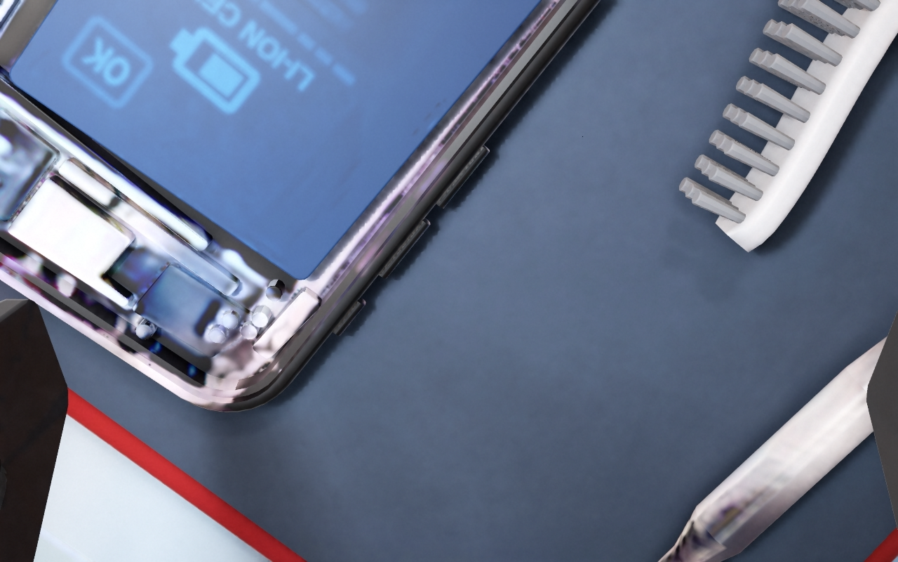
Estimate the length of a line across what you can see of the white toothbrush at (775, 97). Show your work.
Real size ~ 1.4 cm
Edge pixels: (740, 77), (836, 134)
Apparent size = sqrt((836 - 740)**2 + (134 - 77)**2) = 112 px
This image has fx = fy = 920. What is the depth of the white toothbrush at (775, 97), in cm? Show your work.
Distance from the camera = focal length * real size / apparent size = 920 * 1.4 / 112 = 11.5 cm
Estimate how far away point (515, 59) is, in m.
0.120
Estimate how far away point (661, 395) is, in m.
0.140
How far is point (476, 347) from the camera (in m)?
0.137
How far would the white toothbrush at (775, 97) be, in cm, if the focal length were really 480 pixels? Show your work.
Distance from the camera = focal length * real size / apparent size = 480 * 1.4 / 112 = 6.0 cm
